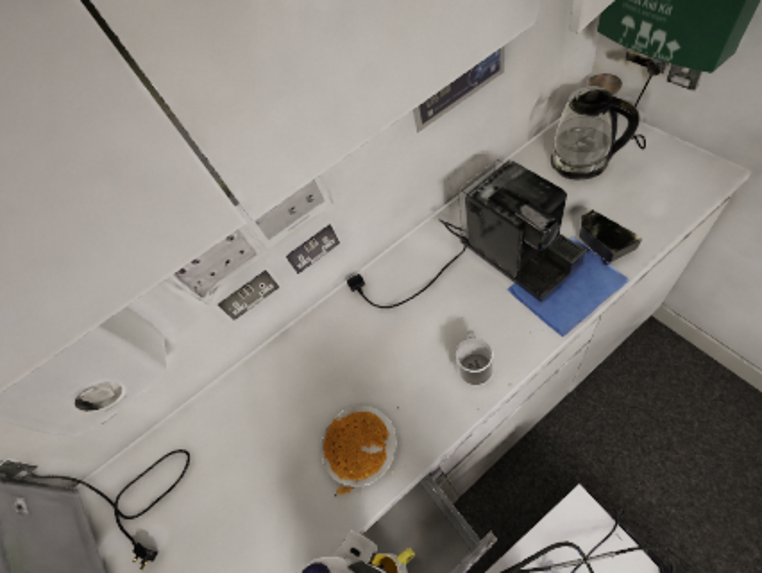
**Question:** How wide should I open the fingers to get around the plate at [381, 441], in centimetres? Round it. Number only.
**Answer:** 18

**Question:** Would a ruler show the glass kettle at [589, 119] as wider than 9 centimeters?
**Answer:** yes

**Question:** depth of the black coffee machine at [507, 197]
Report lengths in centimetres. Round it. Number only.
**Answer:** 105

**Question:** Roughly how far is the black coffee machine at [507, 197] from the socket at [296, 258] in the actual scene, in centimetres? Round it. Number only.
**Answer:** 56

